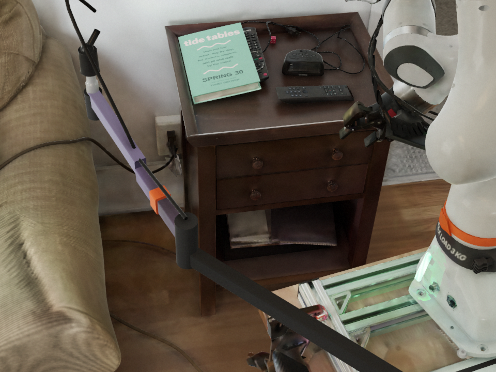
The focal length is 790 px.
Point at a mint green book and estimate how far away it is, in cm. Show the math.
Location: (213, 49)
Edges: (186, 70), (251, 55)
Size in pixels = sqrt((251 - 186)**2 + (70 - 55)**2) = 67 px
Physical size ~ 15.8 cm
Depth = focal length * physical size / size in pixels = 790 * 15.8 / 67 = 186.3 cm
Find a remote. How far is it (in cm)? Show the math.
Location: (307, 96)
Edges: (277, 95), (351, 92)
Size in pixels = sqrt((351 - 277)**2 + (95 - 92)**2) = 74 px
Physical size ~ 17.6 cm
Depth = focal length * physical size / size in pixels = 790 * 17.6 / 74 = 187.9 cm
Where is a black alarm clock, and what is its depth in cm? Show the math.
Location: (308, 65)
Edges: (283, 63), (323, 63)
Size in pixels = 323 - 283 = 40 px
Physical size ~ 9.5 cm
Depth = focal length * physical size / size in pixels = 790 * 9.5 / 40 = 187.6 cm
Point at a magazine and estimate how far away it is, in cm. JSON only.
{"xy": [266, 243], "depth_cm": 213.4}
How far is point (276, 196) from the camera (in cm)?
191.4
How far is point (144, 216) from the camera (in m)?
2.46
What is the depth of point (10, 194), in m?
1.51
